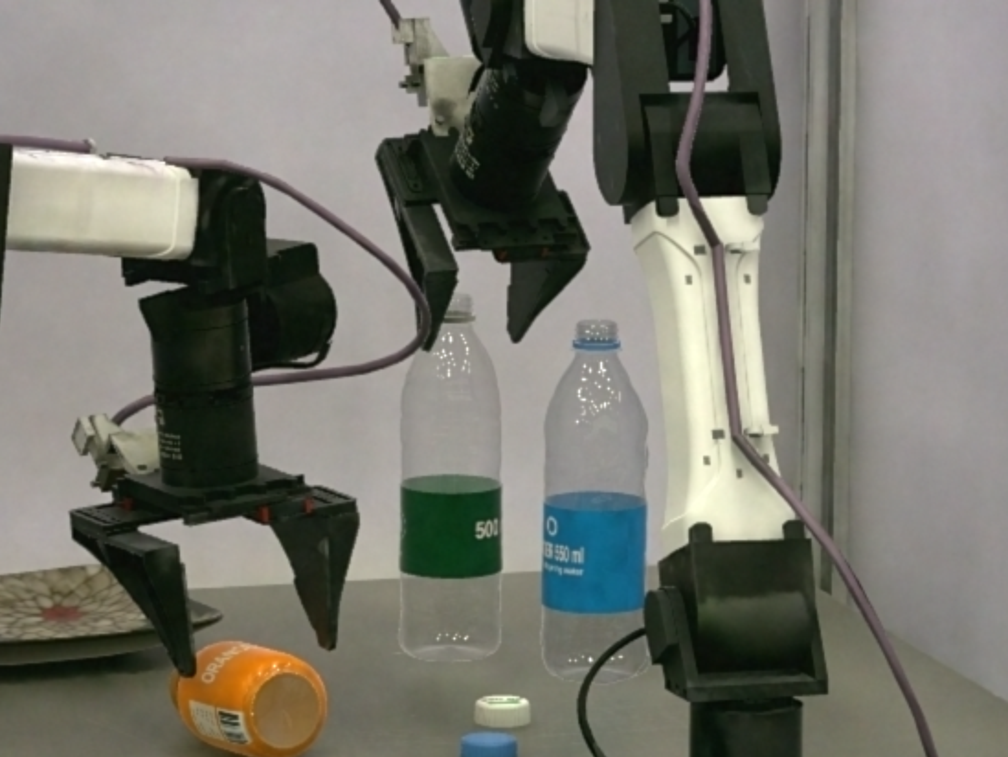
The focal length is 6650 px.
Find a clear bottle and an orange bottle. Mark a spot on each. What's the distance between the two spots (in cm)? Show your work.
Clear bottle: pixel (437, 498), depth ≈ 406.0 cm
Orange bottle: pixel (237, 711), depth ≈ 379.0 cm
Offset in the image plane ≈ 16.2 cm
Depth offset = 406.0 - 379.0 = 27.0 cm
Straight-line distance = √(offset in the image plane² + depth offset²) = √(16.2² + 27.0²) = 31.5 cm
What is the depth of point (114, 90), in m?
4.27
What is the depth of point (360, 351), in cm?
435.5
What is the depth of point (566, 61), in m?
3.92
